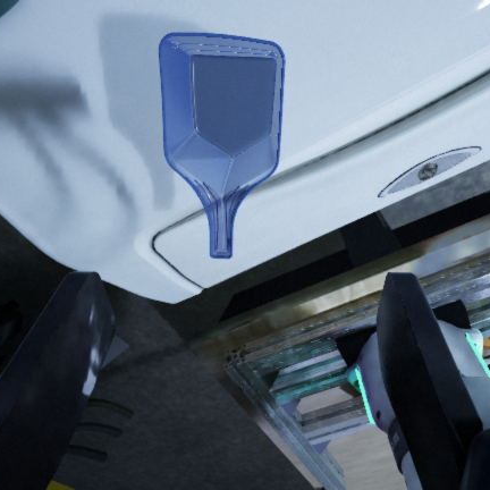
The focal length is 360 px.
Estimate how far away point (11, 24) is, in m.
0.223
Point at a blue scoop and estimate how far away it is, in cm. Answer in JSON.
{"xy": [209, 119], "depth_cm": 25.3}
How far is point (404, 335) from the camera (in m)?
0.076
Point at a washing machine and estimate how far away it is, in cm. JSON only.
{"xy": [272, 214], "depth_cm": 33.0}
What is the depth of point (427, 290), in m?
0.466
